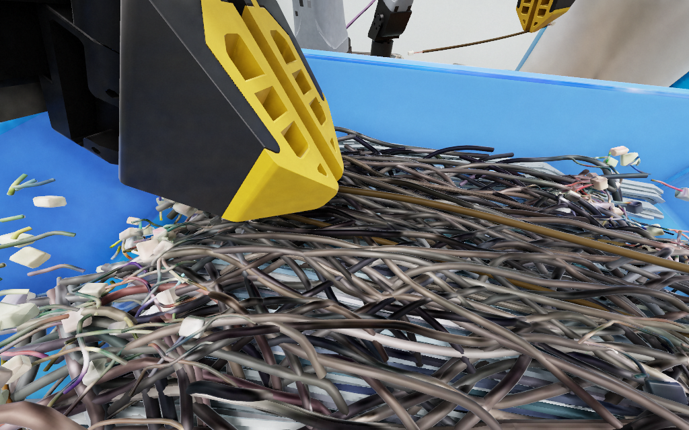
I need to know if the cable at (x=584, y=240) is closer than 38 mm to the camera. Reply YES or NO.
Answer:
NO
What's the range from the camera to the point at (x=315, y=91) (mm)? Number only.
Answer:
87
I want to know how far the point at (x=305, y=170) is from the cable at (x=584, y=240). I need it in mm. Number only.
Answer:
107
